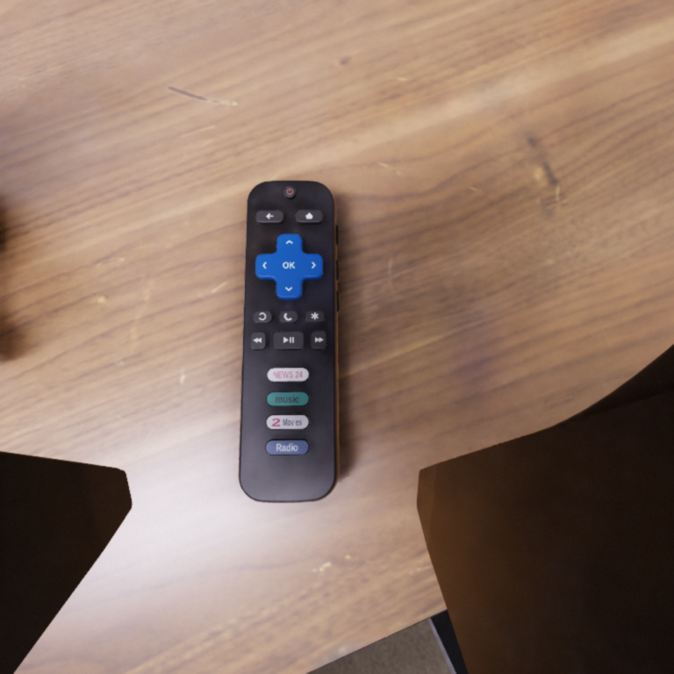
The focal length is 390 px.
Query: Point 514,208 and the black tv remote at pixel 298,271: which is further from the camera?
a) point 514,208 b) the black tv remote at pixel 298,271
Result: a) point 514,208
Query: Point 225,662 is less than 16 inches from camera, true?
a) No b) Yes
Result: b) Yes
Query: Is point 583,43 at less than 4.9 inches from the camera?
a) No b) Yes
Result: a) No
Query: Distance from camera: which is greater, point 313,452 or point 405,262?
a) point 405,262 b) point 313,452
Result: a) point 405,262
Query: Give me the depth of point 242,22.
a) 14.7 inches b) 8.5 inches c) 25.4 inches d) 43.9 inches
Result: b) 8.5 inches
